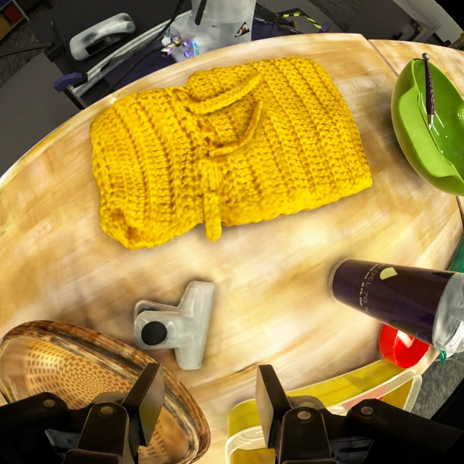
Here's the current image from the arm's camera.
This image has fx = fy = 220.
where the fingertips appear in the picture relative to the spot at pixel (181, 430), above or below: above
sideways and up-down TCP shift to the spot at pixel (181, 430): left by 25 mm, then down by 86 mm
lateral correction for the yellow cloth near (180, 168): left
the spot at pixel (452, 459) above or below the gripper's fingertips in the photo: below
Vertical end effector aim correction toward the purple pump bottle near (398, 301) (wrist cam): up
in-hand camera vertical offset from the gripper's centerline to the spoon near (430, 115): up by 235 mm
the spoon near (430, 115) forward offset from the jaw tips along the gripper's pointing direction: 46 mm
